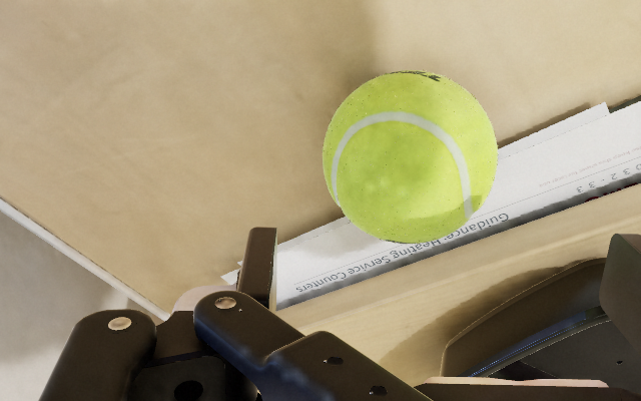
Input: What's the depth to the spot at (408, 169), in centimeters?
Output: 20.3
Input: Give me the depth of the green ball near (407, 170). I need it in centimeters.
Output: 20.3
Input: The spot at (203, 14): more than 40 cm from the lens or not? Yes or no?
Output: no
